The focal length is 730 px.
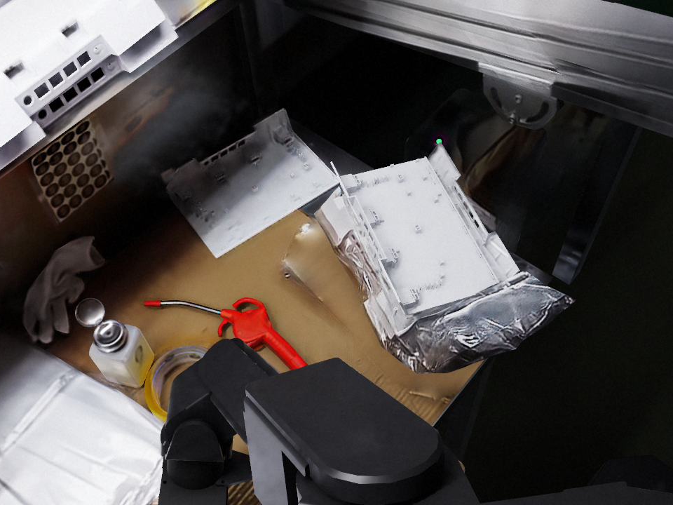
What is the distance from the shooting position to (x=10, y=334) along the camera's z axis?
968mm

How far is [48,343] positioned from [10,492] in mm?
199

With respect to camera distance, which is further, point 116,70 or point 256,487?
point 116,70

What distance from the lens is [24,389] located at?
921 mm

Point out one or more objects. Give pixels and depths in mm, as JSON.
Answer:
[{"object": "dispenser bottle", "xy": [124, 366], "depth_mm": 886}, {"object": "white plastic housing", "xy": [422, 240], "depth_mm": 957}, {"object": "grey work glove", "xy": [43, 295], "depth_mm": 987}, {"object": "red air blow gun", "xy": [247, 330], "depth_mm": 961}]

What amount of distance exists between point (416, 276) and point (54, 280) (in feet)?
1.612

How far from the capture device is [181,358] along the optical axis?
93.9 cm

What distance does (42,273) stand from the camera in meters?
0.980

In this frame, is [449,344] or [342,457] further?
[449,344]

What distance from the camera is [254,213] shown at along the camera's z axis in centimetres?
109.0

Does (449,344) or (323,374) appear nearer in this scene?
(323,374)

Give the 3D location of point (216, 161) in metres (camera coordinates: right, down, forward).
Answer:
(-0.185, -0.140, 1.124)

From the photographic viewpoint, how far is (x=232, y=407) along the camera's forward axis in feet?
1.939

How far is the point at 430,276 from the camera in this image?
92.6 cm

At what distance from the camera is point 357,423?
46.1cm

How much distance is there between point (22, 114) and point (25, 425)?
1.471 feet

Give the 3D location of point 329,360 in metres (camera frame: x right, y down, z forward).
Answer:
(-0.006, 0.082, 0.559)

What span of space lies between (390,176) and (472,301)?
8.52 inches
